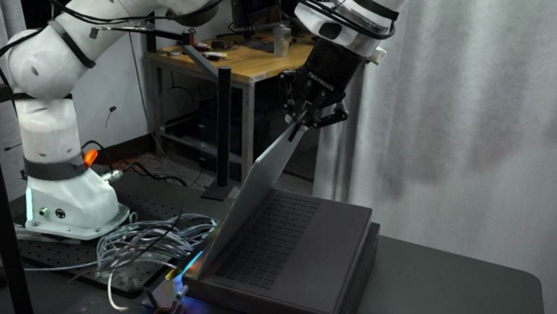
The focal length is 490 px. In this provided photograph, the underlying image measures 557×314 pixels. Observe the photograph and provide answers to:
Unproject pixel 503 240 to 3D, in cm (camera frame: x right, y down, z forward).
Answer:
(104.4, 38.4, 229.1)

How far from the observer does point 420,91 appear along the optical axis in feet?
7.562

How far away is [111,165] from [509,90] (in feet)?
5.339

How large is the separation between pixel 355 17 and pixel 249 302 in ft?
1.440

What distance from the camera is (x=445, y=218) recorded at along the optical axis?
95.66 inches

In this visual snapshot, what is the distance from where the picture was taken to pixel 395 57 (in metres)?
2.337

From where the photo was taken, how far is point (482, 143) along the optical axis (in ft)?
7.273

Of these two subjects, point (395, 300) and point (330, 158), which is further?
point (330, 158)

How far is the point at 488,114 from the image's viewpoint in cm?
216.6

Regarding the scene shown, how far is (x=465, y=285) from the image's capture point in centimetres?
99.1

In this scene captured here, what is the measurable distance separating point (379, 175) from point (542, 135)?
789 millimetres

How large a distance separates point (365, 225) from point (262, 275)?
24.8 centimetres

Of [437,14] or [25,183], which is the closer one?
[25,183]

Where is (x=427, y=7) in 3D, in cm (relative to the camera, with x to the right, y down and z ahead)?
(65.8, -65.8, 218.2)

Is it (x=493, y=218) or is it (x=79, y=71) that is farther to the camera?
(x=493, y=218)

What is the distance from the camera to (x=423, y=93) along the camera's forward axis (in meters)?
2.296

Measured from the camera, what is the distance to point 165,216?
1154mm
